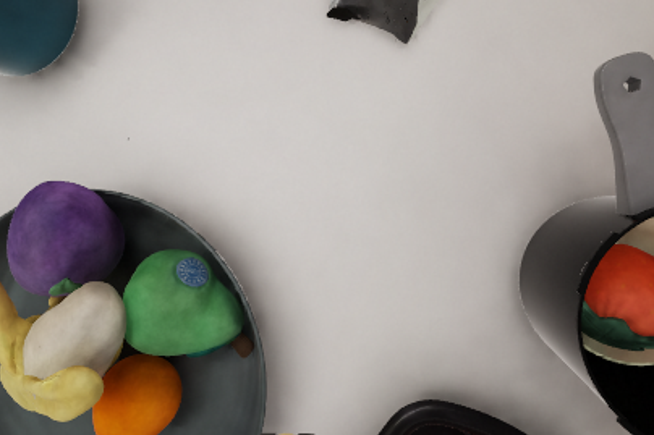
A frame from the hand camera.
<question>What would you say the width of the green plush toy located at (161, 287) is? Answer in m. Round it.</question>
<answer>0.07 m.</answer>
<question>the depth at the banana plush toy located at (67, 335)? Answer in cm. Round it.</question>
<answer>21 cm.</answer>
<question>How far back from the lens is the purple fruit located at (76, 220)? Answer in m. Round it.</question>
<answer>0.22 m.</answer>
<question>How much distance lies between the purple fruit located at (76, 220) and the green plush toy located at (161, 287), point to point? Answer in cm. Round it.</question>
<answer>6 cm.</answer>
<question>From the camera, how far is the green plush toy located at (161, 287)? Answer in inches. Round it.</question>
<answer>9 in.</answer>
